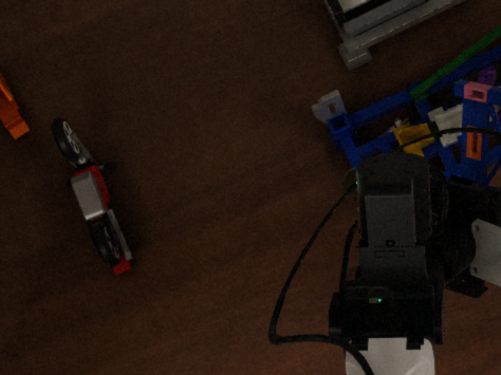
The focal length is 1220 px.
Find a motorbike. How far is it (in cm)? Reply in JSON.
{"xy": [118, 250], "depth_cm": 126.2}
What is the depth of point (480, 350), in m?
1.224
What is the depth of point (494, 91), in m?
1.071
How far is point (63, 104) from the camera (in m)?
1.325
